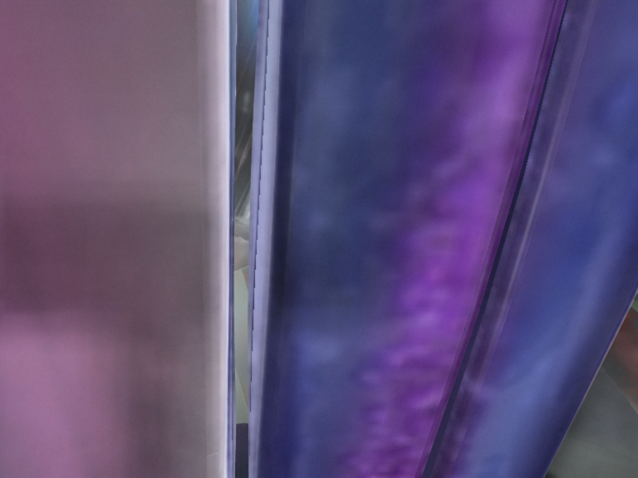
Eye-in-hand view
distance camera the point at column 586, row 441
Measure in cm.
The point at column 586, row 441 is at a depth of 8.0 centimetres.

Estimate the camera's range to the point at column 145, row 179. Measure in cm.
The camera sees the point at column 145, row 179 at a depth of 4.2 centimetres.

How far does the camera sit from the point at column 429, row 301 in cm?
The point at column 429, row 301 lies at roughly 5.2 centimetres from the camera.

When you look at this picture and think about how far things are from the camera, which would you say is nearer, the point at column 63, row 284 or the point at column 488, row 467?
When the point at column 63, row 284 and the point at column 488, row 467 are compared by distance to the camera, the closer is the point at column 63, row 284.

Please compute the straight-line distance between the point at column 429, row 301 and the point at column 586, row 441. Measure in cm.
The actual distance between the point at column 429, row 301 and the point at column 586, row 441 is close to 4.4 centimetres.

